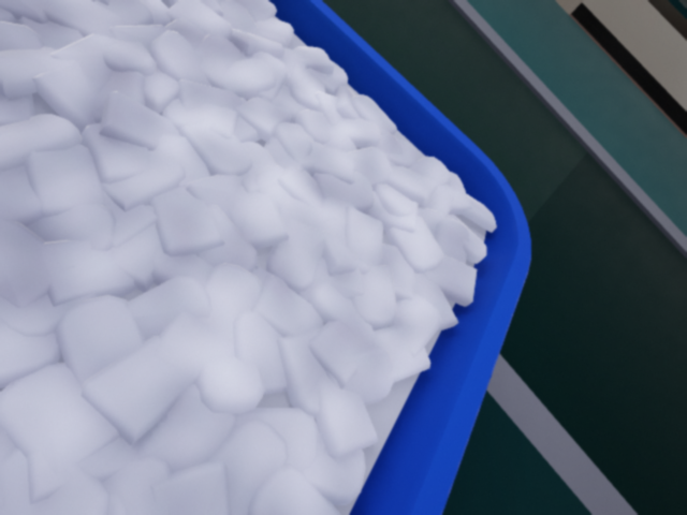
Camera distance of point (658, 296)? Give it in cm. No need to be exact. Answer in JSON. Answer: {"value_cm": 51}
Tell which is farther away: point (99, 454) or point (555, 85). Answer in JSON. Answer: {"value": "point (555, 85)"}
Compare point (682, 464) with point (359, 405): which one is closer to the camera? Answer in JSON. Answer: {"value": "point (359, 405)"}
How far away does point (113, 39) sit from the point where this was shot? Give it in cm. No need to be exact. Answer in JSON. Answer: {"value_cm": 19}
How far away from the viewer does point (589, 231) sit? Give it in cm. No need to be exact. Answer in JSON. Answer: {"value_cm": 51}
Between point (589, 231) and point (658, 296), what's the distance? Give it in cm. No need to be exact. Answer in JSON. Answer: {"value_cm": 12}
